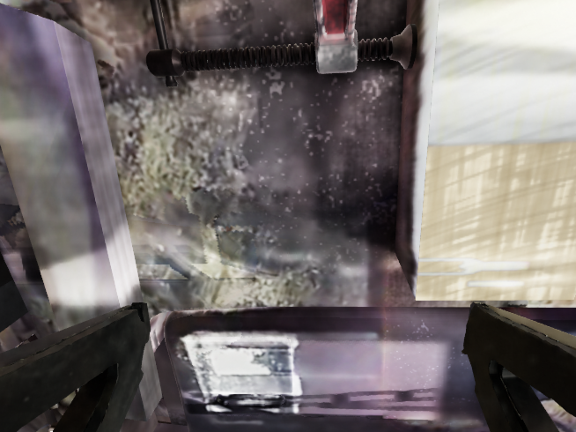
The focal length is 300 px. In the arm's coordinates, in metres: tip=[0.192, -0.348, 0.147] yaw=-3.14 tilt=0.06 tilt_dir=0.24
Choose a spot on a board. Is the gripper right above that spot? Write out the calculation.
Board: pixel (68, 219)
Going straight down, the gripper lands at: (316, 197)
Error right in the picture ≈ -0.133 m
Error up in the picture ≈ -0.008 m
Picture right, in the arm's axes = (cos(yaw), sin(yaw)) = (cos(-3.14), sin(-3.14)) = (-1.000, -0.002)
Picture up, in the arm's axes = (-sin(yaw), cos(yaw)) = (0.002, -1.000)
Move = error right * picture right + error up * picture up = -0.133 * (-1.000, -0.002) + (-0.008) * (0.002, -1.000) = (0.133, 0.008) m
Target = tip + move = (0.192, -0.348) + (0.133, 0.008) = (0.325, -0.340) m
Length of the move = sqrt(0.133^2 + 0.008^2) = 0.133 m
Lined up (within 0.02 m)? 0.133 >= 0.02, so no
